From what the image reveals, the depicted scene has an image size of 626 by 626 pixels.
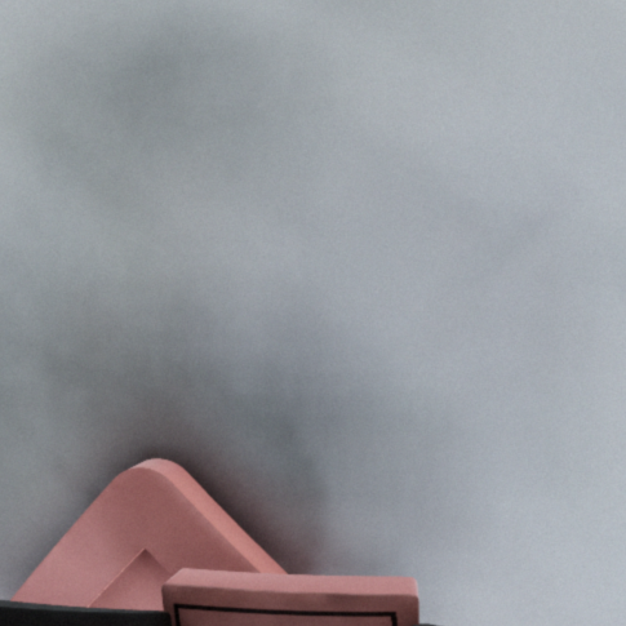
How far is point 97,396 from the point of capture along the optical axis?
4.56 inches

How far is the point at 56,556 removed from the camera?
10.3cm

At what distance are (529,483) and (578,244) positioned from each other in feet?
0.17

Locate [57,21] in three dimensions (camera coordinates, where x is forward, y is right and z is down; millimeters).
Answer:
(124, -67, -75)

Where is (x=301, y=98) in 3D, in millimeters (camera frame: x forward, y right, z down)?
(116, -3, -46)

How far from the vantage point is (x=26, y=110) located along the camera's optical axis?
0.404ft

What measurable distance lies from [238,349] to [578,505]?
0.08 metres

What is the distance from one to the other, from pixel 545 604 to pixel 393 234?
0.280 ft

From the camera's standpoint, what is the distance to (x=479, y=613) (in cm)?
10.4

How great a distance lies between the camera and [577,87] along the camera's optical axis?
0.11 metres

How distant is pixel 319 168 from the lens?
11.4 cm

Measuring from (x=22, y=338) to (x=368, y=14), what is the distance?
10.5cm

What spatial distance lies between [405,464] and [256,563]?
0.117 feet

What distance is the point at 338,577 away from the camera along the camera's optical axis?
0.06 m

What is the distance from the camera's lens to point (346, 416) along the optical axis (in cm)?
11.0

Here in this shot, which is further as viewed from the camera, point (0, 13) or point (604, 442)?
point (0, 13)

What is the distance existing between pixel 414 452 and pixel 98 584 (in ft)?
0.23

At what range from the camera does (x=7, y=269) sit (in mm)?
120

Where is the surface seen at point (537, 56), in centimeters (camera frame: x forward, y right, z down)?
(11.2, 4.7, -5.9)
